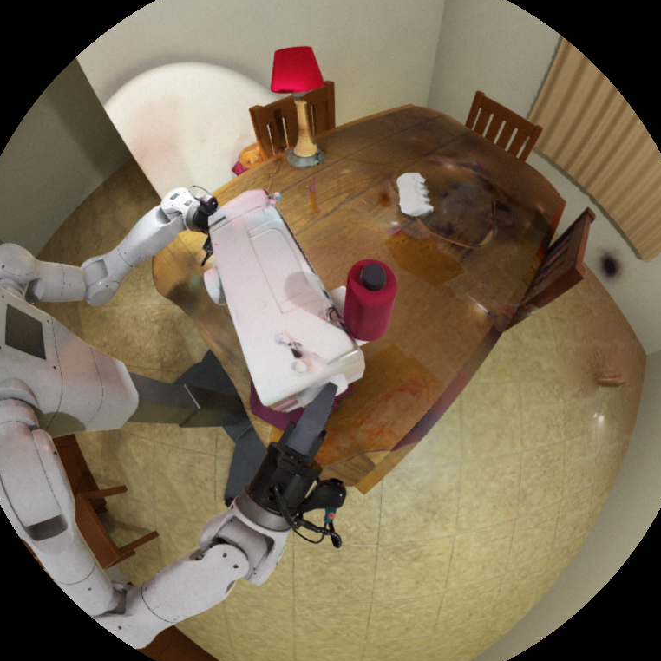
Comparing the red thread cone @ (375, 282) and the white sewing machine @ (265, 257), the smaller distance from the camera belongs to the red thread cone.
Between the surface at (526, 507) and the rope wrapped lamp @ (291, 74), the object deeper in the scene is the surface at (526, 507).
The distance between the lens and the surface at (460, 529) is 107.0 centimetres.
